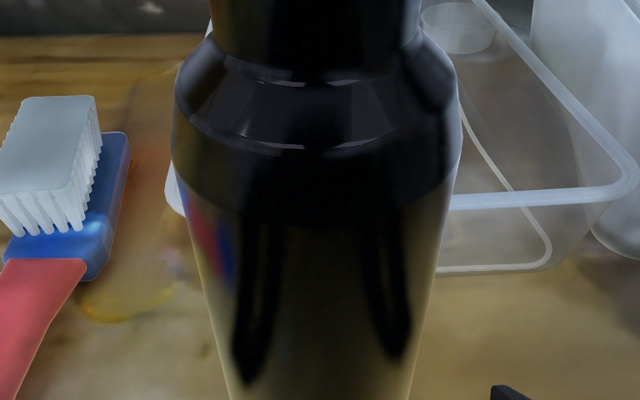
| sensor-to-spot at pixel (85, 97) distance (millimetres) | 199 |
| line length the spot at pixel (232, 338) to the spot at pixel (110, 159) (millimetres) | 149 |
| 3D dist the spot at pixel (85, 97) to the spot at pixel (361, 142) (millimetres) | 177 |
| far object the spot at pixel (232, 338) vs the spot at pixel (110, 159) | spot at pixel (110, 159) |
| distance camera to the spot at pixel (387, 345) (millimetres) | 75 |
| depth reading for the spot at pixel (247, 255) (millimetres) | 60 |
| depth at the spot at pixel (361, 142) (millimetres) | 52 |
| the spot at pixel (239, 204) observed depth (millimetres) | 55 |
